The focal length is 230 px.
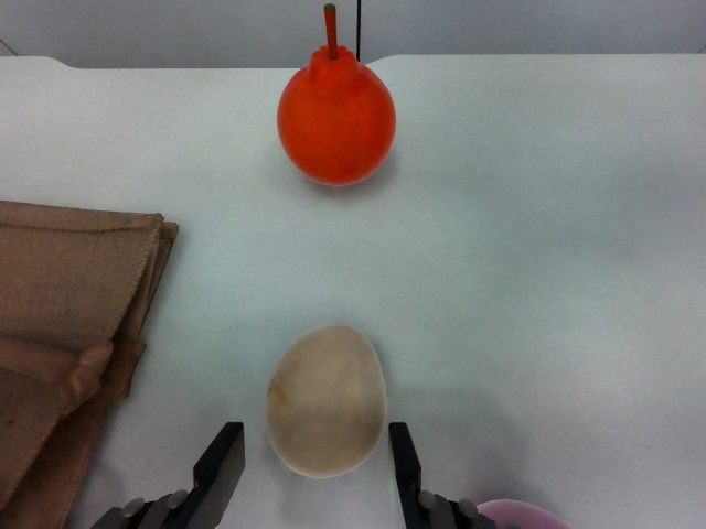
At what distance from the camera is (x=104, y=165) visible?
0.669 feet

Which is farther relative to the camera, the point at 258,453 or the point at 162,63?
the point at 162,63

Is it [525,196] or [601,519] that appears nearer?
[601,519]

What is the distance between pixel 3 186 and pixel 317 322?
292 millimetres

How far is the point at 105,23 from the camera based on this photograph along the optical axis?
0.244 metres

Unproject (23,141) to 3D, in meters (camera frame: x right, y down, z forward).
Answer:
(-0.305, -0.114, 0.216)

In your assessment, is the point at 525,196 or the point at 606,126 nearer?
the point at 525,196

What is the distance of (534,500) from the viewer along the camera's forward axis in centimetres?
11.7

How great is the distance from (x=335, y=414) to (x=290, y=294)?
0.297ft

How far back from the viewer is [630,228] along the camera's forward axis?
178 mm

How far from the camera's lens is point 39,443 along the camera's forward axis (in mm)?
102

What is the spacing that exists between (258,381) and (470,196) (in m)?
0.203

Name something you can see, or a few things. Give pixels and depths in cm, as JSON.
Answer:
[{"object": "round red fruit", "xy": [350, 104], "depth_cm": 13.4}]

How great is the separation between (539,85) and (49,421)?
45.0 cm

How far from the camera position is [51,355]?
11.3 cm

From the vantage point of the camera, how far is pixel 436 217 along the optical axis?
18.2cm

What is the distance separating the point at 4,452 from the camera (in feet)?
0.338

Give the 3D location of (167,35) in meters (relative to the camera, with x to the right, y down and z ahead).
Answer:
(-0.202, -0.249, 0.253)
